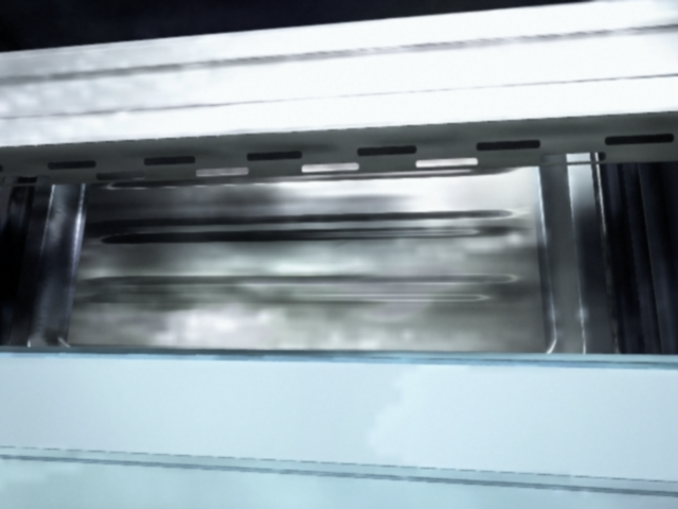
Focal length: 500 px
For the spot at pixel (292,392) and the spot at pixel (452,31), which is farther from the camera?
the spot at pixel (452,31)
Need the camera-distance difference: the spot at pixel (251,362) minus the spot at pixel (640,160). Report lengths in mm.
roughly -24 mm
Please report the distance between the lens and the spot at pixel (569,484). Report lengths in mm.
roughly 70 mm
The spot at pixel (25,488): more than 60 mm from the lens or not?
yes
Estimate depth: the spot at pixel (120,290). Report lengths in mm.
roughly 201 mm
